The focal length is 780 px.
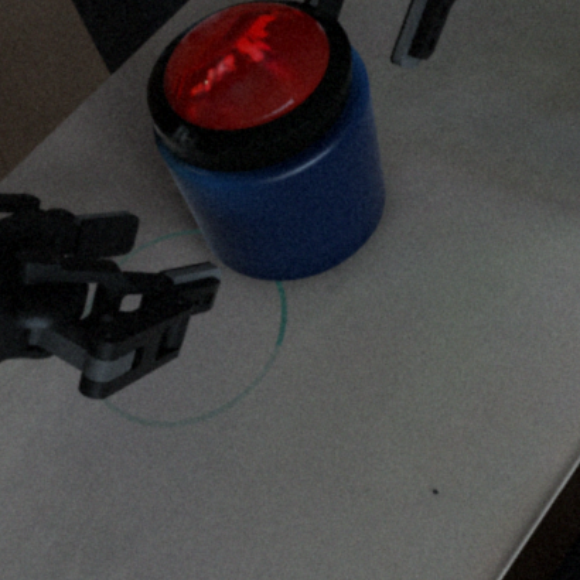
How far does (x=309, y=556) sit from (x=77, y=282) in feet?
0.516

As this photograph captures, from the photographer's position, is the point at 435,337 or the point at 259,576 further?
the point at 435,337

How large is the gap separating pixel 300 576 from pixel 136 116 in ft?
1.034

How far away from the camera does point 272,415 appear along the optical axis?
0.385 metres

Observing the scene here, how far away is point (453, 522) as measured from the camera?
342mm

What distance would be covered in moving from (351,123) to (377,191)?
0.062 metres

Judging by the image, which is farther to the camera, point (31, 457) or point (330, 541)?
point (31, 457)

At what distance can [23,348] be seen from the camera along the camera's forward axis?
280 mm

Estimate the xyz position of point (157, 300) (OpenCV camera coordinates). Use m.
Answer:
(-0.053, 0.004, 0.312)

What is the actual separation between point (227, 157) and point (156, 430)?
0.144m

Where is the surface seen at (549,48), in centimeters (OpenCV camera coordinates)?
(15.2, -14.2, 47.1)

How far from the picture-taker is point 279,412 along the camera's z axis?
15.15 inches

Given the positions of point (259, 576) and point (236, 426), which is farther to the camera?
point (236, 426)

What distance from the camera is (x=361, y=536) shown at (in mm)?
347

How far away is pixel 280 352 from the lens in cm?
40.2

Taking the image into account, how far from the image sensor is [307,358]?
39.7cm

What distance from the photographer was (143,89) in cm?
52.8
